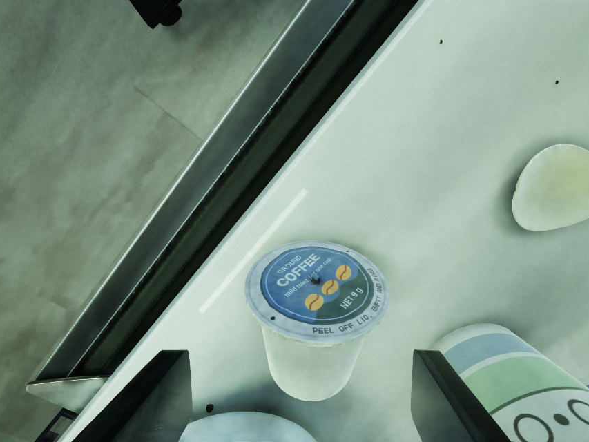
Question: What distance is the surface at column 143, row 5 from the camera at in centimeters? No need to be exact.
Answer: The range from the camera to the surface at column 143, row 5 is 69 cm.

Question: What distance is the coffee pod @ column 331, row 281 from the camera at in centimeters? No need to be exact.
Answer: The depth of the coffee pod @ column 331, row 281 is 9 cm.

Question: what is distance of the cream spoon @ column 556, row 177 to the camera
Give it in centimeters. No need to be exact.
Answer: The range from the camera to the cream spoon @ column 556, row 177 is 10 cm.

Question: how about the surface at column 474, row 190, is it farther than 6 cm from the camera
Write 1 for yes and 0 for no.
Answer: 1

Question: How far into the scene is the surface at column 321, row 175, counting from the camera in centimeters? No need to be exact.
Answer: The surface at column 321, row 175 sits 11 cm from the camera.

